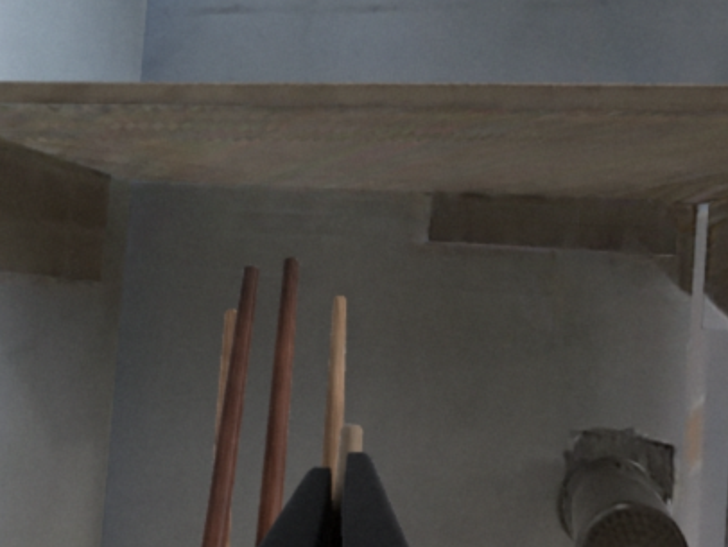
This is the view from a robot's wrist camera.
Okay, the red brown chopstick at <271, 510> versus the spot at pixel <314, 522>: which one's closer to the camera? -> spot at pixel <314, 522>
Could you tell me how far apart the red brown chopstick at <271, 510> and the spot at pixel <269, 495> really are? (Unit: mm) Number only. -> 4
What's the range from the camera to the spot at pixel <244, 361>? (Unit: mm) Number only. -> 181
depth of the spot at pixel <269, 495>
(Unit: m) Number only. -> 0.170
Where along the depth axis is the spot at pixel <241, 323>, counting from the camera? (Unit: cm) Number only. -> 18.5
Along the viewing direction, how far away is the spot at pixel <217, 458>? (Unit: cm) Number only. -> 17.0
